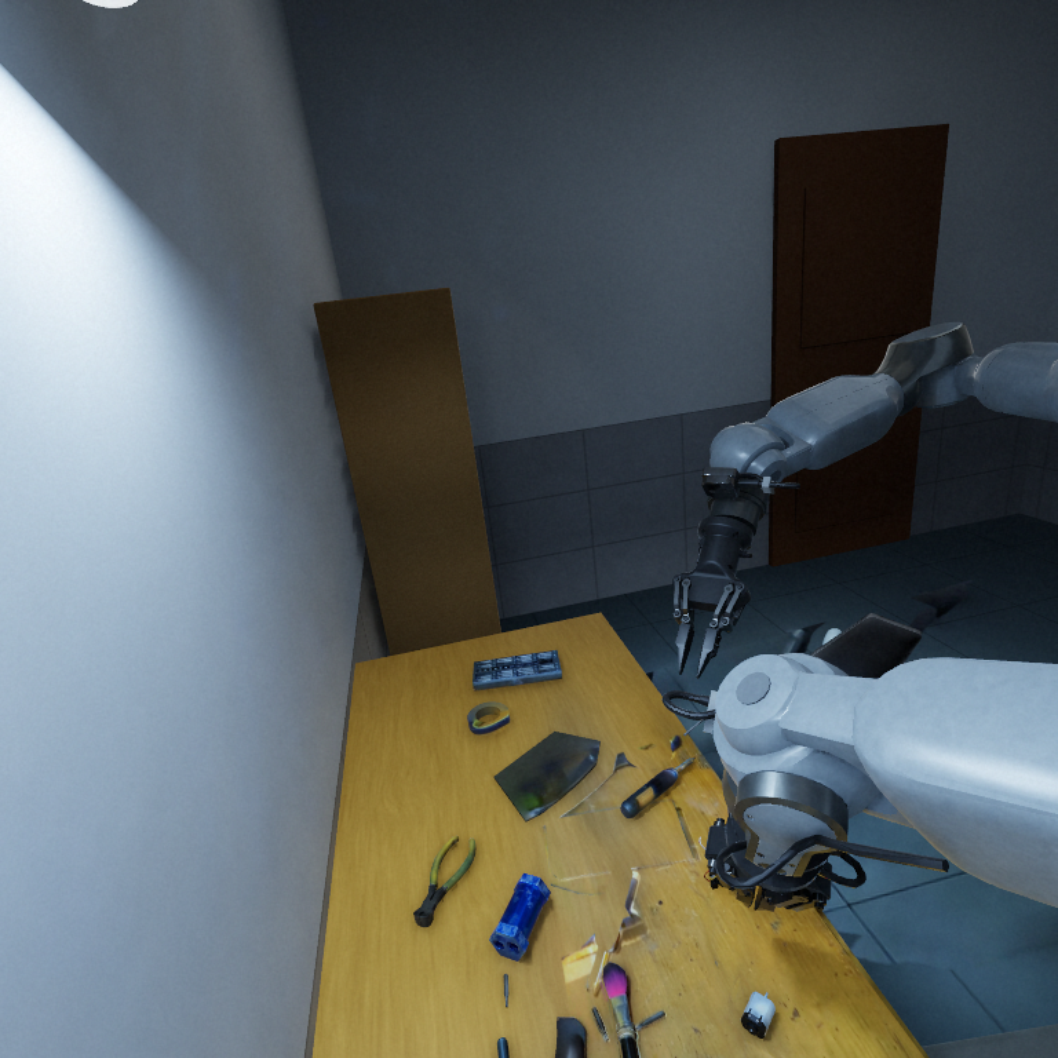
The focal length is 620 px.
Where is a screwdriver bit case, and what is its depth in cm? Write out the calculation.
Position in the image: (511, 668)
Edge pixels: (472, 676), (560, 664)
Apparent span = √((560 - 472)² + (676 - 664)²) = 89 px
True span ≈ 15.0 cm
Depth = focal length · true span / apparent span = 620 · 15.0 / 89 = 104.5 cm
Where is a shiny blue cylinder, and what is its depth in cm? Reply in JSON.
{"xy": [521, 923], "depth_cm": 59.5}
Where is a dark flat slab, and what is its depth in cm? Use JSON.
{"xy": [553, 759], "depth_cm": 84.2}
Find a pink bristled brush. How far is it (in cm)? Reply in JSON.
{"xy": [619, 1002], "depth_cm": 53.4}
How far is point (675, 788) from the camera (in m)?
0.773
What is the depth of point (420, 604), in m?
1.602
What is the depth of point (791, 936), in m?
0.583
